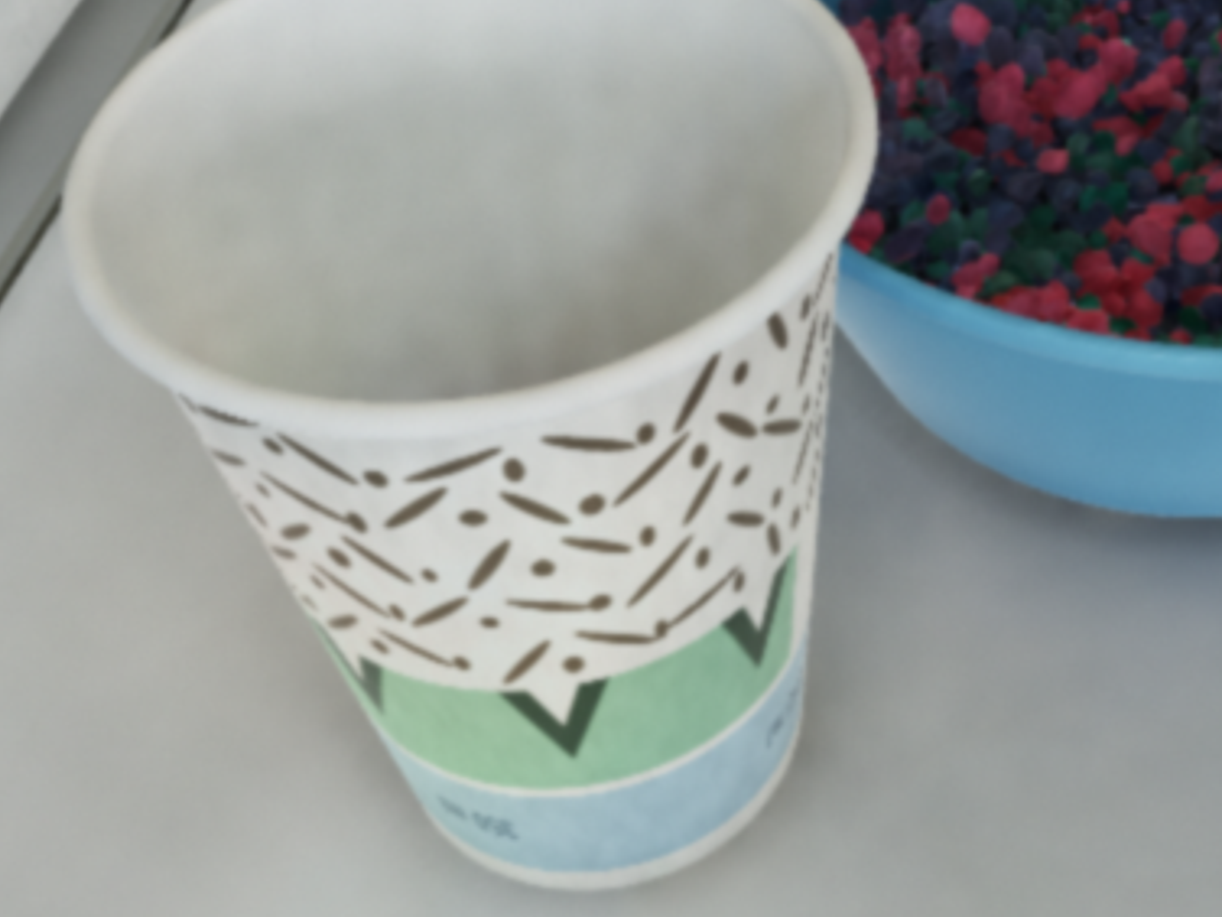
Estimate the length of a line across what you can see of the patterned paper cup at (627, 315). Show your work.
True size ≈ 8.1 cm
Edges: (273, 557), (877, 145)
Apparent size = √((877 - 273)² + (557 - 145)²) = 731 px
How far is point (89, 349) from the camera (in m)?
0.34
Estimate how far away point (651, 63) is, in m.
0.23
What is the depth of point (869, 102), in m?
0.20
